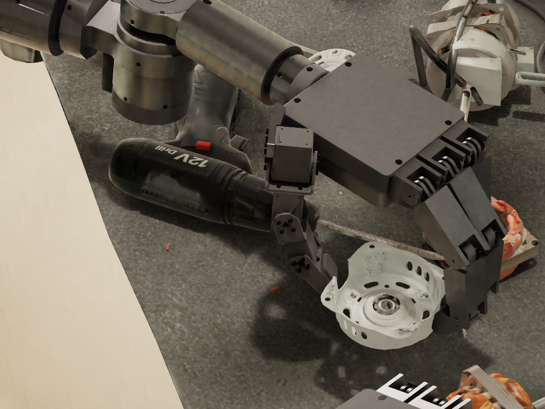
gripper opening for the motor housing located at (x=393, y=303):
8 centimeters
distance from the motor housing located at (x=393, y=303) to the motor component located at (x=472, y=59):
31 centimeters
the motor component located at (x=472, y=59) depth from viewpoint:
143 centimeters
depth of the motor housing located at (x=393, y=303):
122 centimeters
